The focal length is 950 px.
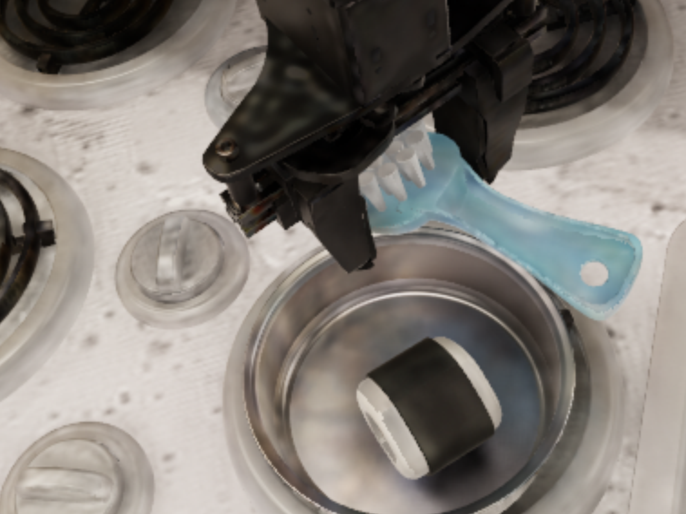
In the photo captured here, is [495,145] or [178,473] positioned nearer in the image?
[495,145]

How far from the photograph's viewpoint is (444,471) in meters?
0.29

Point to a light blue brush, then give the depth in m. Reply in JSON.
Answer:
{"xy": [426, 161], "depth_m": 0.273}

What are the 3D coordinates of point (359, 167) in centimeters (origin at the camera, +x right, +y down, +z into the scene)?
(0.4, -2.1, 22.6)

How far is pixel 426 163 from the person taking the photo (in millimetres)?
273

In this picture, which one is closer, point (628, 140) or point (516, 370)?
point (516, 370)

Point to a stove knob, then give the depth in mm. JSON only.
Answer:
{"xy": [71, 491], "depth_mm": 304}

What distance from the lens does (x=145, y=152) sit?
0.41 meters

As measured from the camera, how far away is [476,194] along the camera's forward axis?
0.28 metres

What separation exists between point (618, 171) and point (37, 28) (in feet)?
0.89

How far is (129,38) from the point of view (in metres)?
0.43

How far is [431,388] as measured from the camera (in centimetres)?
27.1

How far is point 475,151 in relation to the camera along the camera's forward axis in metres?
0.27

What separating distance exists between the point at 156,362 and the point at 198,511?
0.06m

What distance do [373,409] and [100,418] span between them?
0.12 meters

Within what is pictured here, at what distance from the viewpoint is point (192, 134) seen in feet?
1.35

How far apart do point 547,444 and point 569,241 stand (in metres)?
0.06

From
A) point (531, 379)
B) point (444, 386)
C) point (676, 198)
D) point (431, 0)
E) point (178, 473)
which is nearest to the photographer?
point (431, 0)

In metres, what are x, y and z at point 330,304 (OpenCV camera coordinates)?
(-0.004, 0.016, 0.326)
